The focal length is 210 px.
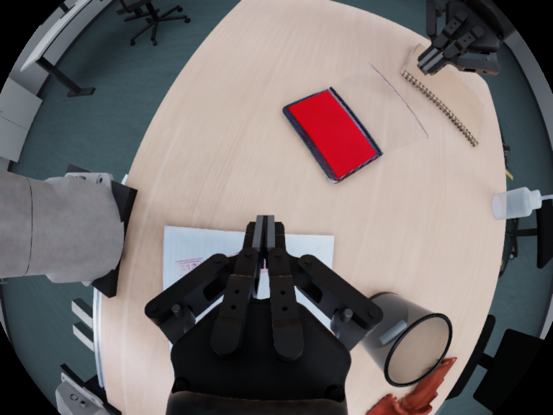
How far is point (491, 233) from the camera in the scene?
23.6 centimetres

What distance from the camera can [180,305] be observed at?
93 millimetres

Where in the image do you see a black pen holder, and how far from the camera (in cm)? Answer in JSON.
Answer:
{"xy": [415, 346], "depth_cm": 17.2}

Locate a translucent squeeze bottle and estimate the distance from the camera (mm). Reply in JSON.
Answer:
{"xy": [502, 210], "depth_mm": 212}

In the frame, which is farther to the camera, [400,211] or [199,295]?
[400,211]

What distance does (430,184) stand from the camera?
0.814 ft

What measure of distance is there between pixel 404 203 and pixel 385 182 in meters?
0.040

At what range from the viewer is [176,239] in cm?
23.7

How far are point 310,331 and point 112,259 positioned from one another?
27.5cm

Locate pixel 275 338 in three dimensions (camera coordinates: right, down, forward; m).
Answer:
(0.000, 0.053, 0.072)

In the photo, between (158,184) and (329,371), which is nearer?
(329,371)

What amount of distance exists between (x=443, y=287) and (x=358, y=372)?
18.2cm

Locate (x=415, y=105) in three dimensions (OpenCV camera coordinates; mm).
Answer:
(237, -174, 266)

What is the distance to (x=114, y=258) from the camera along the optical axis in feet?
0.708

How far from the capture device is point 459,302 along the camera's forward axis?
8.78 inches

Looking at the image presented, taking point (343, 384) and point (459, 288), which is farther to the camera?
point (459, 288)

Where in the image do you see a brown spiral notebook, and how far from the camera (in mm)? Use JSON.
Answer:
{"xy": [465, 107], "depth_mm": 259}

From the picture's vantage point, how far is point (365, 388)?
209 mm

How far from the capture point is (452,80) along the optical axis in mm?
262

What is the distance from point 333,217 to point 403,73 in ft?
1.002
